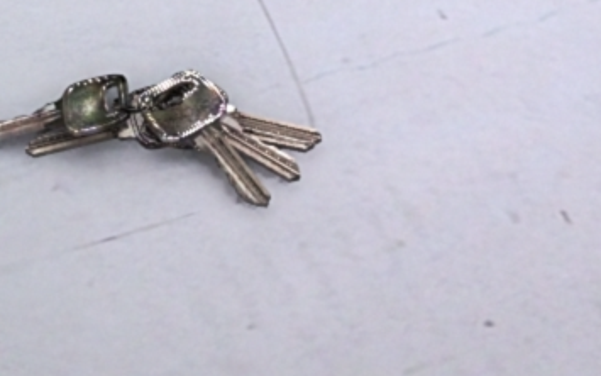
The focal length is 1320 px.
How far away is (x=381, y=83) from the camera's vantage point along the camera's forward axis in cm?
41.7

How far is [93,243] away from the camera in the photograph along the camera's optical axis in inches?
14.98

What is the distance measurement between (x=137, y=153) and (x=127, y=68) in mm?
35

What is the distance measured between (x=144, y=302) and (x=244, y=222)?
0.125 feet

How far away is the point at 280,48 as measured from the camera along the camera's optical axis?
1.399 feet

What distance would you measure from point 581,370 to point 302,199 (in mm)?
93

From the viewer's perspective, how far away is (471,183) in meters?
0.392

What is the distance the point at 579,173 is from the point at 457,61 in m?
0.056

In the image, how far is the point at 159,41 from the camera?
1.407 feet

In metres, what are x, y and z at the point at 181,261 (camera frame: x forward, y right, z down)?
(0.376, -0.034, 0.021)

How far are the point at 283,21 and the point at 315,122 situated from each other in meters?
0.045

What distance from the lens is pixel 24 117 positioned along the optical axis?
1.323ft

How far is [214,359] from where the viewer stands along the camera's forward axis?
1.170ft

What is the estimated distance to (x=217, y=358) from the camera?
357mm

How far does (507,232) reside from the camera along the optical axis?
38.1cm

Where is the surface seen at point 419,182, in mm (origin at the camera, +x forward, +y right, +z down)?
(392, 35, -2)

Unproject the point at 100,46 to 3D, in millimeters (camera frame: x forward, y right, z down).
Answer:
(428, -65, -46)
